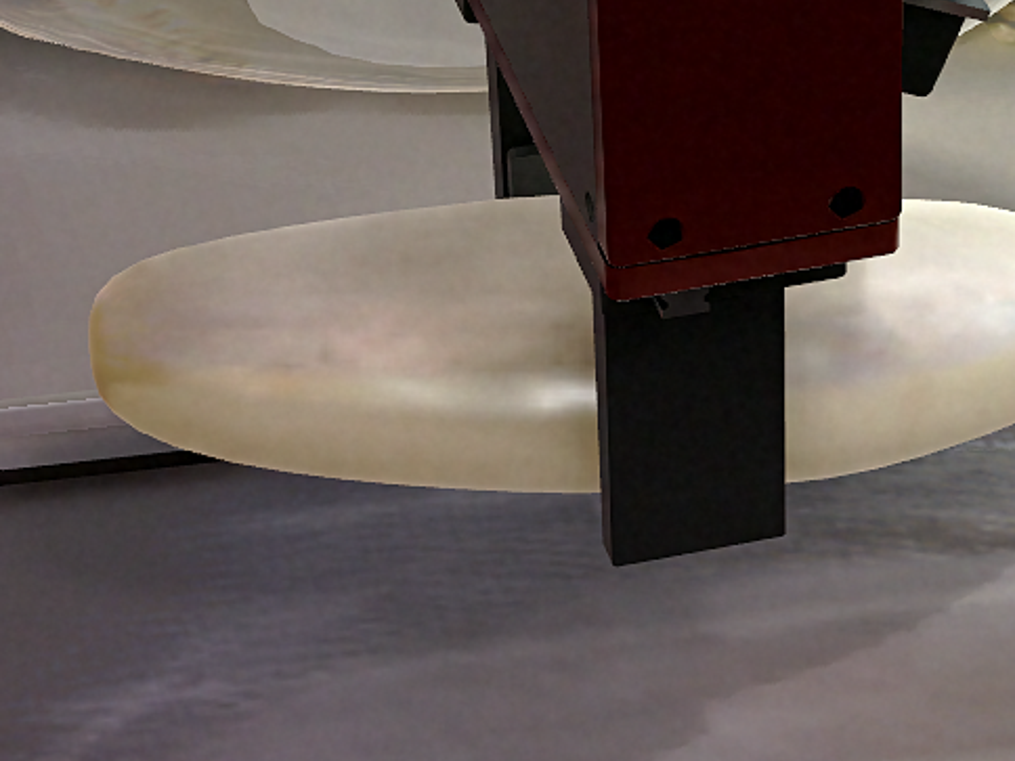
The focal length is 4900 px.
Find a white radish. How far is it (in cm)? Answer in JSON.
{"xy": [378, 395], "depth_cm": 76.3}
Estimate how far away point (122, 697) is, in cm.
79.0
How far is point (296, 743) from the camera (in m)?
0.781
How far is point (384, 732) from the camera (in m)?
0.784
